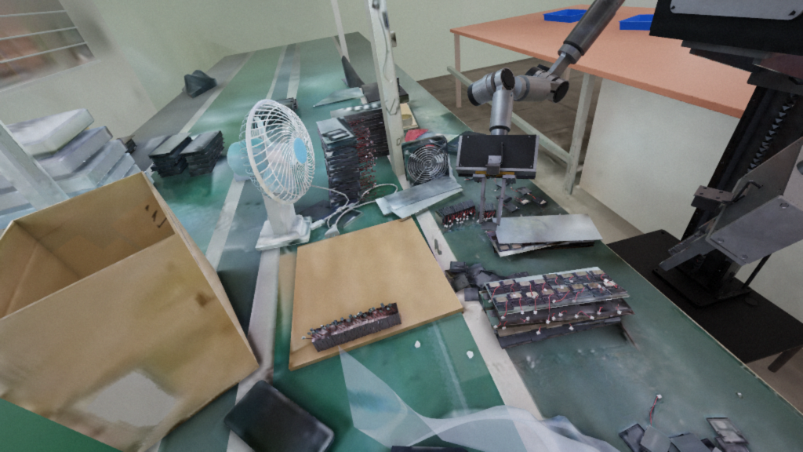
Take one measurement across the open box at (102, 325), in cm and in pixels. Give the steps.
Physical size ≈ 42.0 cm
Edges: (22, 216), (176, 427)
Size in the image = √((176 − 22)² + (427 − 216)²) = 261 px
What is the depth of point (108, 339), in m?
0.395
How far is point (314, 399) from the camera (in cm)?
50.2
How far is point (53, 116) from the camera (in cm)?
105.9
